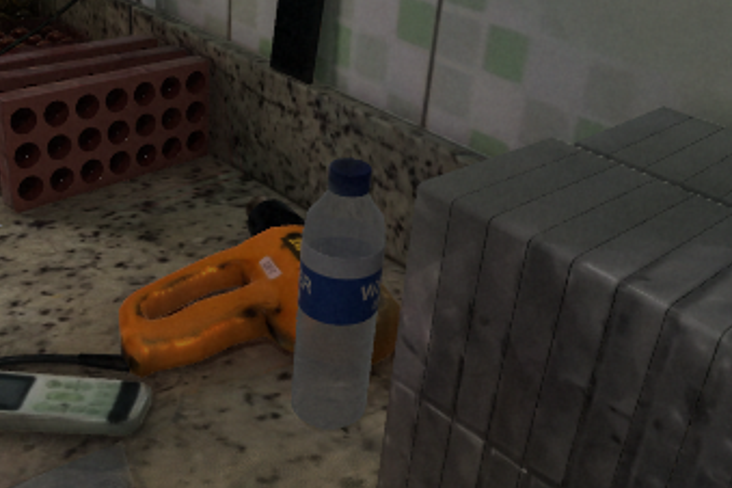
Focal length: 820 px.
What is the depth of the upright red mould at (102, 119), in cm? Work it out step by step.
Real span ≈ 13.7 cm
Endpoints: (94, 75), (115, 183)
Span in the image = √((115 − 94)² + (183 − 75)²) = 110 px
Distance from the camera = focal length × real span ÷ span in the image = 820 × 13.7 ÷ 110 = 102.1 cm
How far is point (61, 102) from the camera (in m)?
0.921
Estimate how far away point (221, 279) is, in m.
0.803
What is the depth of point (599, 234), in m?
0.424
